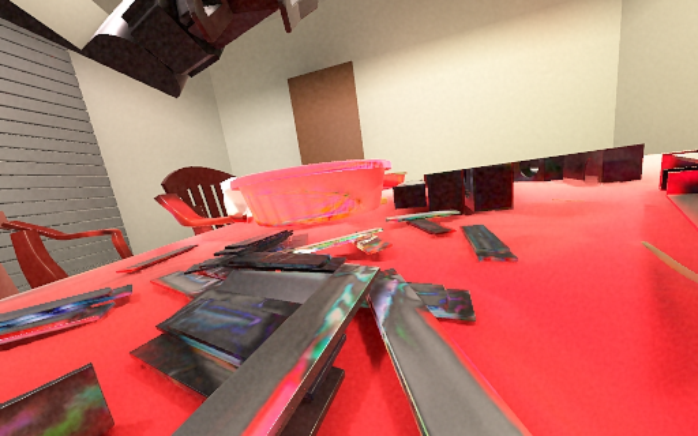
[request] Could a parallel gripper set to 3 cm close around the pink basin located at 288,188? Reply YES or NO.
[reply] NO
[request] Ranking the dark grey strip located at 488,250 and the dark flat strip located at 210,374 by distance from the camera, which comes out farther?
[reply] The dark grey strip, it's more distant.
[request] In this picture, how far from the camera is the pink basin located at 288,188?
[reply] Maybe 16.2 cm.
[request] The dark grey strip located at 488,250 and the pink basin located at 288,188: distance?
[reply] That's roughly 13.8 cm.
[request] Can u tell how long the pink basin located at 288,188 is
[reply] Around 13.1 cm, longest side.
